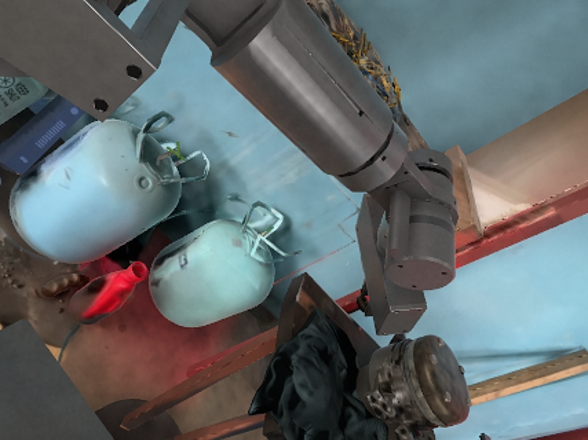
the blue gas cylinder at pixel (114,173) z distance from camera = 0.868m
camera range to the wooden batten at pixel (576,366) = 1.181m
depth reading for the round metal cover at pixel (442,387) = 0.554m
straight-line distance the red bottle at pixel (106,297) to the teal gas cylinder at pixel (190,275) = 0.179m
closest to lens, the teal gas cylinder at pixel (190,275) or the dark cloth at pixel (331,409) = the dark cloth
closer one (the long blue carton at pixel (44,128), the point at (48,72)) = the point at (48,72)
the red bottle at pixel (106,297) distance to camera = 0.947m
